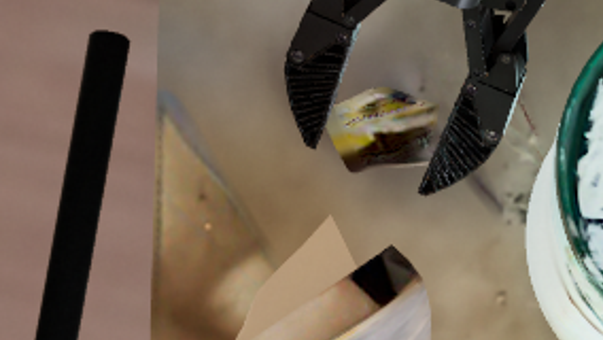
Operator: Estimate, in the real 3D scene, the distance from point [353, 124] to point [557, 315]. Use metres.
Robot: 0.16
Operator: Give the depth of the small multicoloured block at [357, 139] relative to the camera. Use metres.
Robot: 1.72
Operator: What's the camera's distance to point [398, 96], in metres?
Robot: 1.72
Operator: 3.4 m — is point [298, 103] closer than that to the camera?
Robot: Yes.
